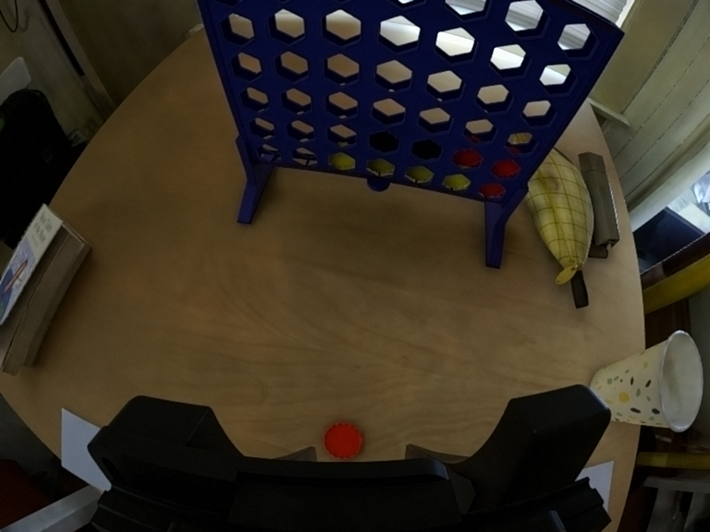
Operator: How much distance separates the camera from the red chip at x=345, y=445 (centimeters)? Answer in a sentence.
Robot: The range from the camera to the red chip at x=345, y=445 is 22.6 centimeters.
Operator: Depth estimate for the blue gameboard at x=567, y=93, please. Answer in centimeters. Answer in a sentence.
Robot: The distance from the camera to the blue gameboard at x=567, y=93 is 14.6 centimeters.
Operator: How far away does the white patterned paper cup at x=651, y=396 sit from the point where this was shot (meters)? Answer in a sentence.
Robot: Seen from the camera, the white patterned paper cup at x=651, y=396 lies at a depth of 0.151 meters.
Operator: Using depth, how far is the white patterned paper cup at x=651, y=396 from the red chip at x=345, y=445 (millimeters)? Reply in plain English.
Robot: Straight-line distance, the white patterned paper cup at x=651, y=396 to the red chip at x=345, y=445: 263 millimeters.
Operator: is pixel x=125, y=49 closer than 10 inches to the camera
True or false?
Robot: false
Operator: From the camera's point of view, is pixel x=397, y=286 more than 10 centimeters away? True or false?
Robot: true
